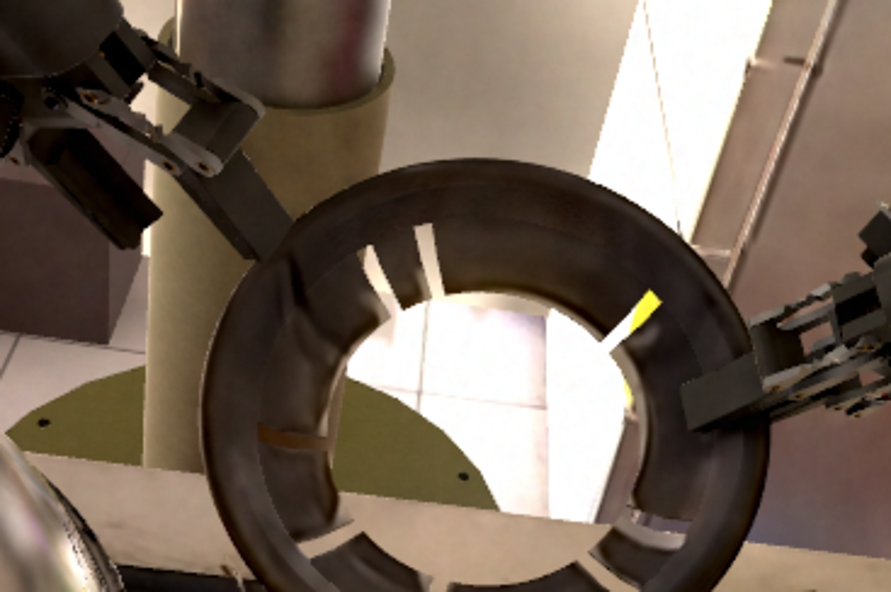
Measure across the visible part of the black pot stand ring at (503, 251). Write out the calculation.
Actual span: about 25.7 cm
Edges: (199, 423), (772, 423)
Span in the image = 772 - 199 = 573 px
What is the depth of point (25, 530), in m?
0.362
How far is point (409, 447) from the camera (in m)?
1.434
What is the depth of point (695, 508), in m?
0.589
